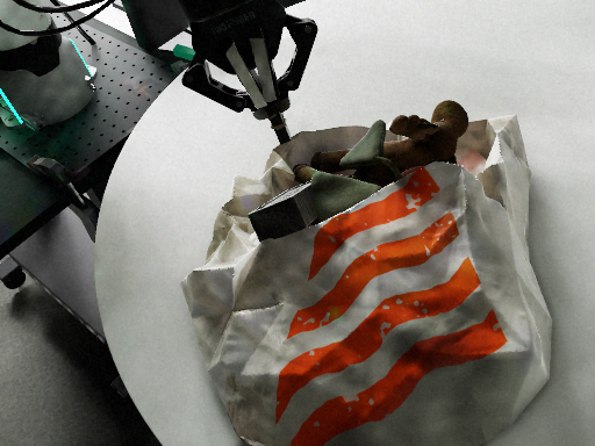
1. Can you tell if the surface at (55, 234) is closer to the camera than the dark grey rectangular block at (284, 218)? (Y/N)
N
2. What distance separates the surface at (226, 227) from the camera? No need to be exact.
Approximately 0.60 m
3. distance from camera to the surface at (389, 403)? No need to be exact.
Approximately 0.45 m
